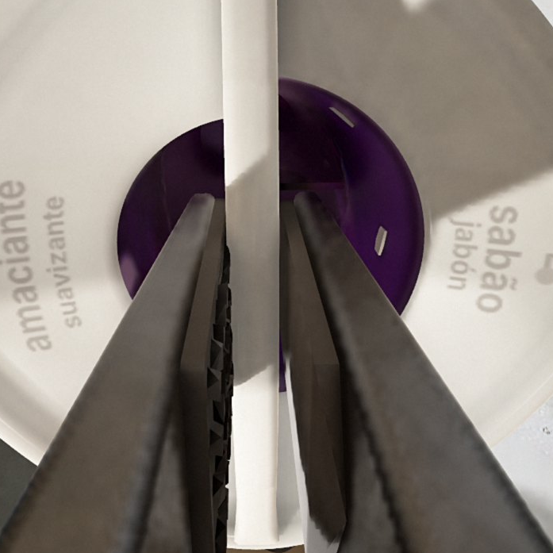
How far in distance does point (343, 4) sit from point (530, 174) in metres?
0.042

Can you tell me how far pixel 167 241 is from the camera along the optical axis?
66 mm

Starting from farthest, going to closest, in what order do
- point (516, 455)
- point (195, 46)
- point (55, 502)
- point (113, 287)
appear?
point (516, 455) → point (113, 287) → point (195, 46) → point (55, 502)

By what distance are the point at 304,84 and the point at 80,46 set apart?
0.132 feet

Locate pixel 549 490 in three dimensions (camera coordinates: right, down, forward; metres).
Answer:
(0.168, 0.131, 0.347)

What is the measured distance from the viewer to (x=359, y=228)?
0.446 ft

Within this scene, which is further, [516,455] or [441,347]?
[516,455]

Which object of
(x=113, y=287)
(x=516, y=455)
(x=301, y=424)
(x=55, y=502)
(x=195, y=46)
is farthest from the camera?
(x=516, y=455)

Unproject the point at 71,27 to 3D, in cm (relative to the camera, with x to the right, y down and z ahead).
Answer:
(-3.1, -3.8, 7.5)

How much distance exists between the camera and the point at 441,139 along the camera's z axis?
91mm

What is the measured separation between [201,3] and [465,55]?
4.2 cm

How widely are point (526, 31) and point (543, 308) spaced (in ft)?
0.164

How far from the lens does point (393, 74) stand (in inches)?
3.37

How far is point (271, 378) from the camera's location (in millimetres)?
79

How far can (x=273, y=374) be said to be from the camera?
79 mm

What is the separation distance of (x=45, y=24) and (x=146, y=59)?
0.051 feet

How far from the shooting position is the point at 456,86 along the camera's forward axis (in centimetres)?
8.4

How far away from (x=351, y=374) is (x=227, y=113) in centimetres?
4.0

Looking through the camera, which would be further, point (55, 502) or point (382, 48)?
point (382, 48)

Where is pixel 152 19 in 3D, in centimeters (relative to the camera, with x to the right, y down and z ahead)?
(-1.9, -4.0, 7.7)

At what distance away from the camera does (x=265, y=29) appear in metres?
0.065

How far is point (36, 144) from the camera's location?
0.085m
